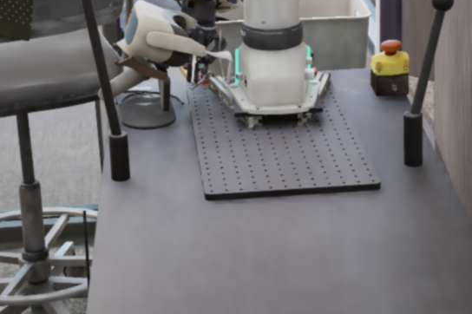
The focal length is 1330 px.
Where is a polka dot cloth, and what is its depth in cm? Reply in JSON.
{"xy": [11, 12], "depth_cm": 275.6}
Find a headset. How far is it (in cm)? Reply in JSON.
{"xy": [145, 26], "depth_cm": 255.5}
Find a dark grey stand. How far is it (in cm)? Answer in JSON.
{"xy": [160, 118], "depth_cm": 264.7}
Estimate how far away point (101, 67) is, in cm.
232.2
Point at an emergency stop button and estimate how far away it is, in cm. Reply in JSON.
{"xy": [394, 81], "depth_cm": 272.1}
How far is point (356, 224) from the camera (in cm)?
216.7
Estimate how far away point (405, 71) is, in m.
2.714
